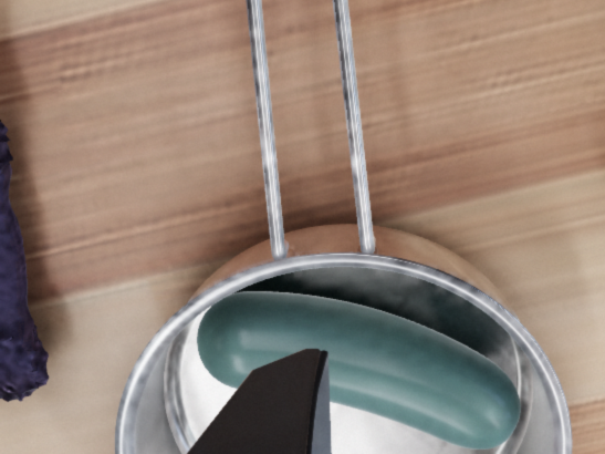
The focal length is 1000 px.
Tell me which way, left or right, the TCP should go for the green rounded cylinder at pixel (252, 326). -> left
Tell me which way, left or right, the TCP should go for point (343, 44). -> left
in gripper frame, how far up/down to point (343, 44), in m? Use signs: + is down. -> -0.04
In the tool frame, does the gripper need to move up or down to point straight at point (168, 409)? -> down
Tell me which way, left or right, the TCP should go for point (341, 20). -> left
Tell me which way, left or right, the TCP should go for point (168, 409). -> left
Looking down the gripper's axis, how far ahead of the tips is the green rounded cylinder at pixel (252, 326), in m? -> 0.06
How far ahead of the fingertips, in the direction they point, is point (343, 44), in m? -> 0.06
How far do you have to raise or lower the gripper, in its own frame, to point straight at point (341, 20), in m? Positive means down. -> -0.05
